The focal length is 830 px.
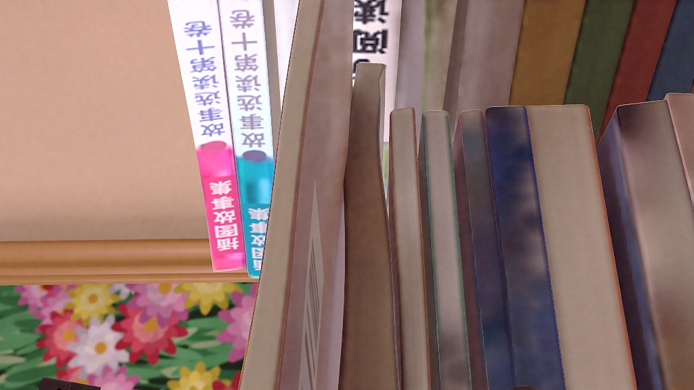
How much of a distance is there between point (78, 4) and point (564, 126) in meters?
1.10

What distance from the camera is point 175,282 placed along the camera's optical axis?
3.134 ft

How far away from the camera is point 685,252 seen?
0.601ft

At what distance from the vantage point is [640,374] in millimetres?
186

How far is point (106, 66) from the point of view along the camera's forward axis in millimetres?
1125

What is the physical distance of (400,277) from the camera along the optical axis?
7.50 inches

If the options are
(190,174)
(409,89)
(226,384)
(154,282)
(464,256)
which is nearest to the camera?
(464,256)

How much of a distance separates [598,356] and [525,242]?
0.03 metres

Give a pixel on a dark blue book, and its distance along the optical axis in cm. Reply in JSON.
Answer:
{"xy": [507, 133], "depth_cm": 20.5}

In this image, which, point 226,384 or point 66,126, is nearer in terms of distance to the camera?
point 226,384

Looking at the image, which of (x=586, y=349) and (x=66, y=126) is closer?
(x=586, y=349)

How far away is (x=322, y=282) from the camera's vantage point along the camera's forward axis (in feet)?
0.52

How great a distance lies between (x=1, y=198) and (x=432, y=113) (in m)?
0.93

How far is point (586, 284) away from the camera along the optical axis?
0.19 m

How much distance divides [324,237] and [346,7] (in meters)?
0.07

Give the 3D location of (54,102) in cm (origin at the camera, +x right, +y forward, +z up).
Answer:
(-38.7, 109.4, 12.2)

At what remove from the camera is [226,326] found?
0.93 m

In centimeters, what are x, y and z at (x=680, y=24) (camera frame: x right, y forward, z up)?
(12.5, 31.0, 6.4)
